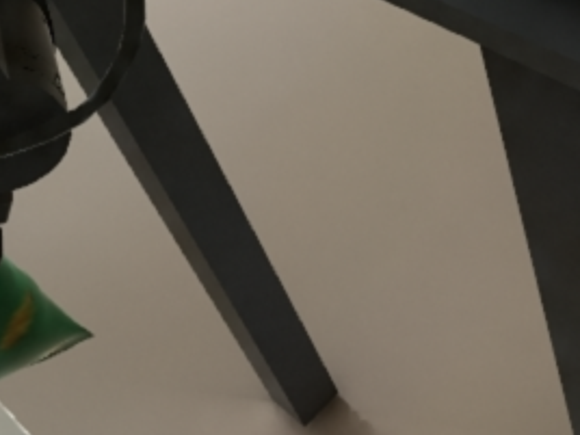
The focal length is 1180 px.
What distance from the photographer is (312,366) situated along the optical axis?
116.8 cm

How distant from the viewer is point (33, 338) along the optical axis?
645mm

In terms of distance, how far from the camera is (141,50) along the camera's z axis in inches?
32.96

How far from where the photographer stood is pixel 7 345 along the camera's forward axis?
2.069ft

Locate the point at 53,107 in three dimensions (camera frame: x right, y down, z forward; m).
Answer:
(-0.085, -0.039, 0.416)

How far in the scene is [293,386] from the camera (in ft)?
3.81

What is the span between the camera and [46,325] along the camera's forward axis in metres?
0.65

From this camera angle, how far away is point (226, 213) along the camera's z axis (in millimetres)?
978

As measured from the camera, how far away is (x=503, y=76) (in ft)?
1.31

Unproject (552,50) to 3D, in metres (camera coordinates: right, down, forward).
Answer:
(0.071, -0.045, 0.323)

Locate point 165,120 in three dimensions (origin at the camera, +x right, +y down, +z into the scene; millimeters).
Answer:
(-94, -74, 884)

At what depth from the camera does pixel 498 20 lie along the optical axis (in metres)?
0.34
